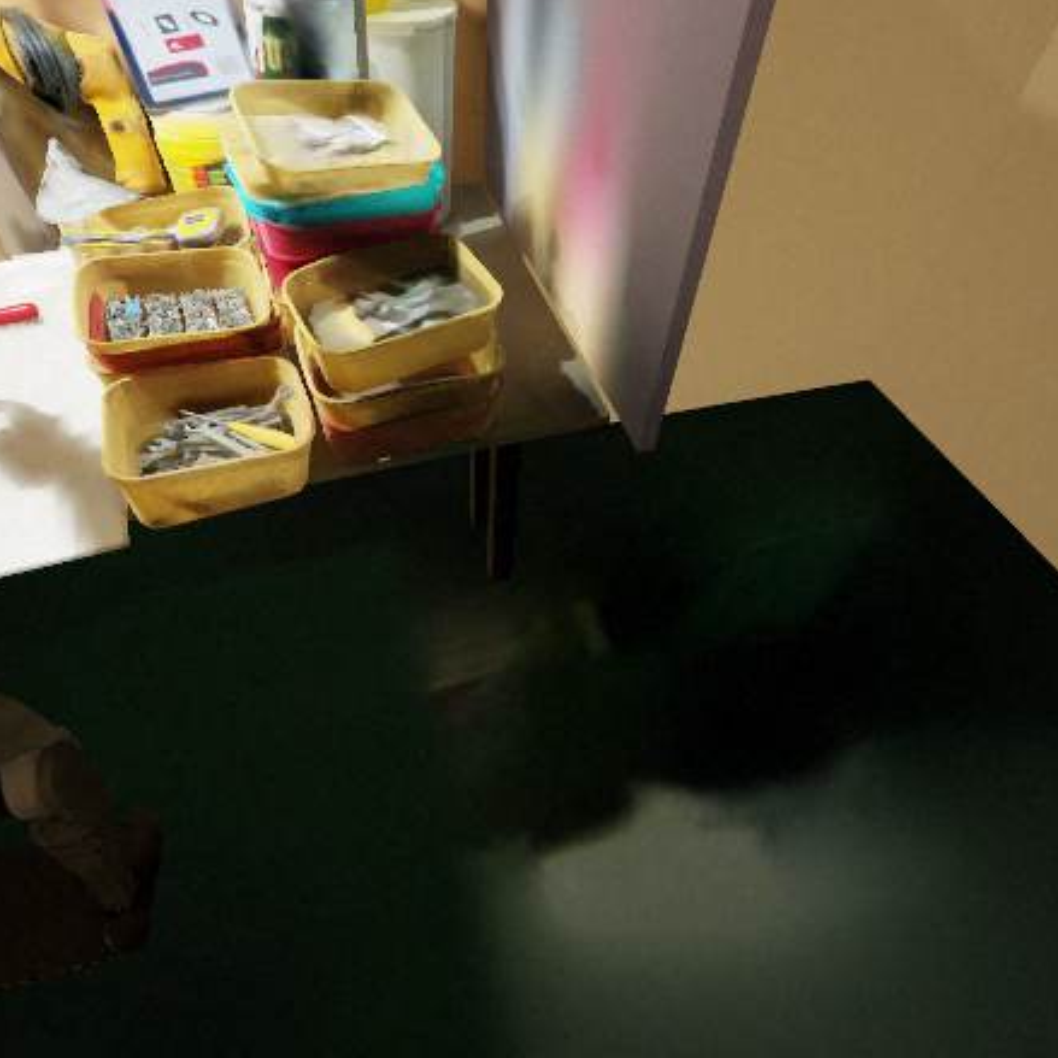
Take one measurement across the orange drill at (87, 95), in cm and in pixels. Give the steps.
Real size ≈ 10.6 cm
Endpoints: (54, 110), (126, 79)
Size in pixels = √((126 − 54)² + (110 − 79)²) = 78 px
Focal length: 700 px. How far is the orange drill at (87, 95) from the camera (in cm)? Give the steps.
Depth = focal length × real size ÷ size in pixels = 700 × 10.6 ÷ 78 = 95.1 cm
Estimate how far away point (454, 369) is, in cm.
89.9
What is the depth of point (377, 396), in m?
0.70
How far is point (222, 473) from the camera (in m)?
0.70
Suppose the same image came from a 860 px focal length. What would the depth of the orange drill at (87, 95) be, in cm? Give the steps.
Depth = focal length × real size ÷ size in pixels = 860 × 10.6 ÷ 78 = 116.9 cm
